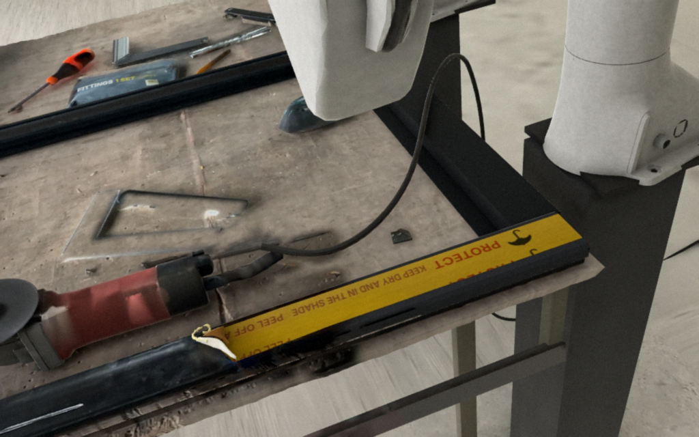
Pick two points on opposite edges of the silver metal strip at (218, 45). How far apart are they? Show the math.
Actual size ≈ 16.6 cm
Edge pixels: (190, 56), (266, 29)
Size in pixels = √((266 − 190)² + (56 − 29)²) = 81 px
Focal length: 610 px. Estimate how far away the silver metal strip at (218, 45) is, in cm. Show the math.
Distance = focal length × actual size ÷ size in pixels = 610 × 16.6 ÷ 81 = 125.0 cm
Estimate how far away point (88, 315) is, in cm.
60.2
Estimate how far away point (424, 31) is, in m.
0.174
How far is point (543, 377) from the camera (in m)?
1.017
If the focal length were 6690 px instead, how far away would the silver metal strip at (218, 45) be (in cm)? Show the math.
Distance = focal length × actual size ÷ size in pixels = 6690 × 16.6 ÷ 81 = 1371.0 cm
